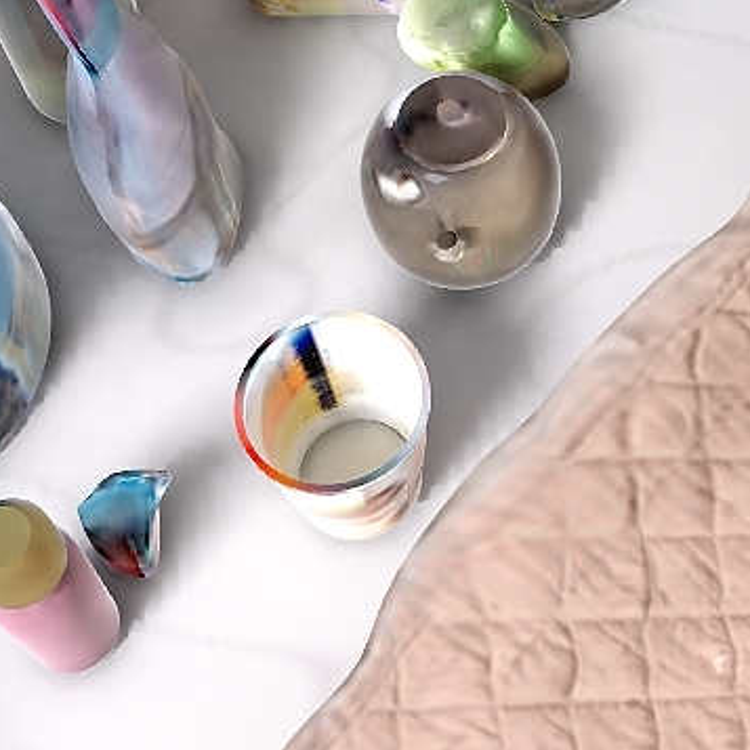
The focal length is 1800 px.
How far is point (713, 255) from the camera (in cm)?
75.2
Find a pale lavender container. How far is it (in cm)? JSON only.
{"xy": [173, 143], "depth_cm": 73.8}
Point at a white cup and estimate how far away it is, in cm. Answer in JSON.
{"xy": [337, 435], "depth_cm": 74.6}
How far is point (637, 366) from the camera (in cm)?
72.8
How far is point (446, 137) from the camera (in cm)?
73.0
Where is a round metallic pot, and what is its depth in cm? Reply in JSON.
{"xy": [425, 238], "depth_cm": 74.2}
